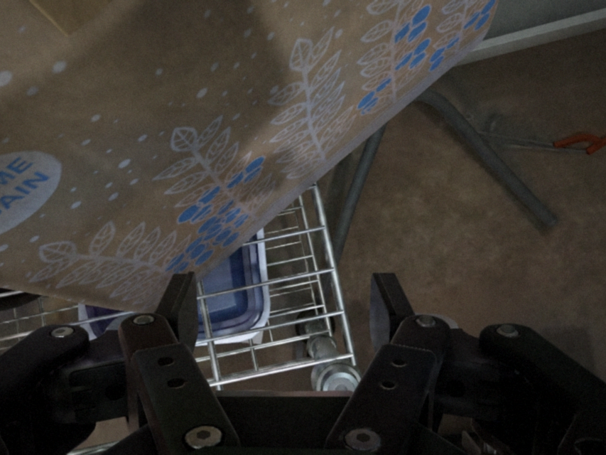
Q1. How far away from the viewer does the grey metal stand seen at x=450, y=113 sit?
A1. 119.4 cm.

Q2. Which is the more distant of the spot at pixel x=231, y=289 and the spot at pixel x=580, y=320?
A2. The spot at pixel x=580, y=320.

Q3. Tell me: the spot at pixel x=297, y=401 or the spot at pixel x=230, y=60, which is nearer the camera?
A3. The spot at pixel x=297, y=401.

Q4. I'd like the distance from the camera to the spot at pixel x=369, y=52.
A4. 31.0 cm.

